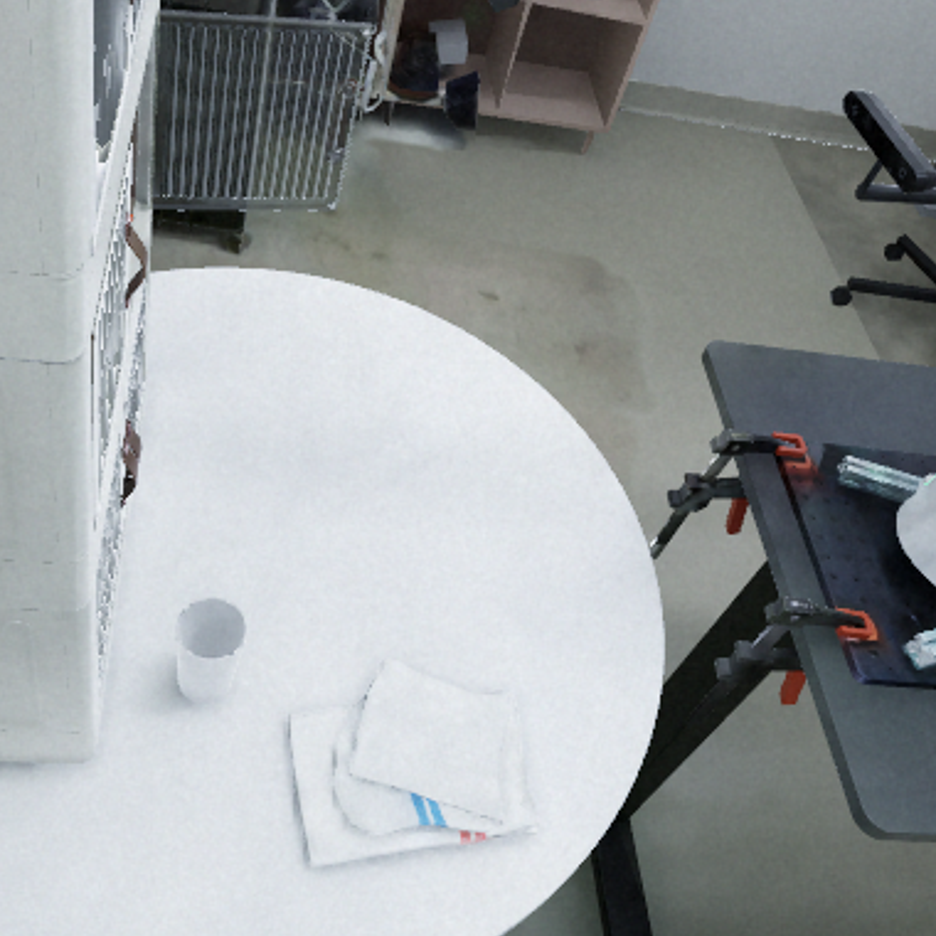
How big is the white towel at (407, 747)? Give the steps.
True size ≈ 16.1 cm
Endpoints: (337, 744), (499, 752)
Size in the image = √((499 - 337)² + (752 - 744)²) = 162 px
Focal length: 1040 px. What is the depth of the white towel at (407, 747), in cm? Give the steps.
Depth = focal length × true size / size in the image = 1040 × 16.1 / 162 = 103.4 cm
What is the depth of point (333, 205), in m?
1.061
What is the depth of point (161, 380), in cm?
128.1
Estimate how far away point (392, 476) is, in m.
1.251
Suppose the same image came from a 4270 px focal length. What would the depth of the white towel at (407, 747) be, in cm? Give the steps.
Depth = focal length × true size / size in the image = 4270 × 16.1 / 162 = 424.4 cm
